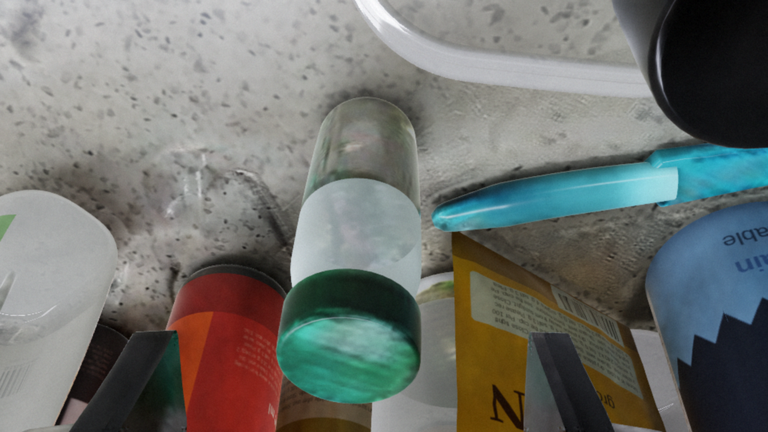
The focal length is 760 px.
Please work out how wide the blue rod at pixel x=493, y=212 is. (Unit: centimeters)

1.9 centimeters

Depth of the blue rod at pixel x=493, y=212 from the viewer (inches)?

12.2 inches

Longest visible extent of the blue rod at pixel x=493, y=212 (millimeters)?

98 millimeters

